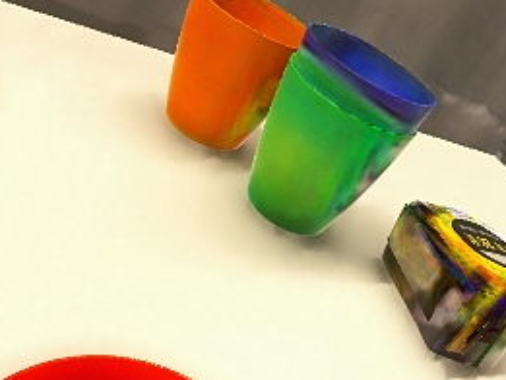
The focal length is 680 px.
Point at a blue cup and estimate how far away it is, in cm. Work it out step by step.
Pixel: (369, 99)
Edge pixels: (300, 41), (424, 118)
Span in the image = sqrt((424 - 300)^2 + (118 - 41)^2) = 146 px
True span: about 7.2 cm
Depth = focal length * true span / span in the image = 680 * 7.2 / 146 = 33.5 cm
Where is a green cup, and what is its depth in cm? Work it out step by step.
Pixel: (303, 173)
Edge pixels: (264, 125), (367, 189)
Span in the image = sqrt((367 - 264)^2 + (189 - 125)^2) = 121 px
True span: about 6.3 cm
Depth = focal length * true span / span in the image = 680 * 6.3 / 121 = 35.4 cm
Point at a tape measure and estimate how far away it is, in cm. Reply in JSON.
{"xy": [472, 289], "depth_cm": 32.6}
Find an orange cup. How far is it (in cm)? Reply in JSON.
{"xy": [247, 57], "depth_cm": 35.7}
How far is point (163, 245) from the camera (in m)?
0.299
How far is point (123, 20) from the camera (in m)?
0.778
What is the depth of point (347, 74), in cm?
31.2
